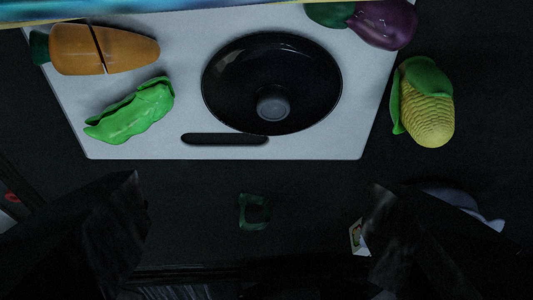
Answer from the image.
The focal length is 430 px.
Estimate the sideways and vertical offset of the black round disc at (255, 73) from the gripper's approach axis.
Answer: left by 0.5 centimeters, down by 5.6 centimeters
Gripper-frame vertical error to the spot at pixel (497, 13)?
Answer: down by 1.2 centimeters
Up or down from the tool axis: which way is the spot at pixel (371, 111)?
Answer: down
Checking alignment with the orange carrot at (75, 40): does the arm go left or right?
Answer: left
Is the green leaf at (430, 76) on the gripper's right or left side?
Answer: right
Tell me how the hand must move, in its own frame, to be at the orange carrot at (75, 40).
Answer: left by 12.3 centimeters, down by 2.0 centimeters, forward by 18.5 centimeters
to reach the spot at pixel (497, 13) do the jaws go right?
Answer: yep
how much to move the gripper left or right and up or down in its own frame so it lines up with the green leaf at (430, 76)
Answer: right by 12.2 centimeters, down by 5.1 centimeters
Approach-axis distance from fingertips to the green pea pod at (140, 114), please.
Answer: 20.7 centimeters
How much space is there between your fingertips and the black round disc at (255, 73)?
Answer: 22.5 centimeters
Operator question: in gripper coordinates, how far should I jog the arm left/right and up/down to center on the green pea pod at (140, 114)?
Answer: left by 9.6 centimeters, down by 8.6 centimeters
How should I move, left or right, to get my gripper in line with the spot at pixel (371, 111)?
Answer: right
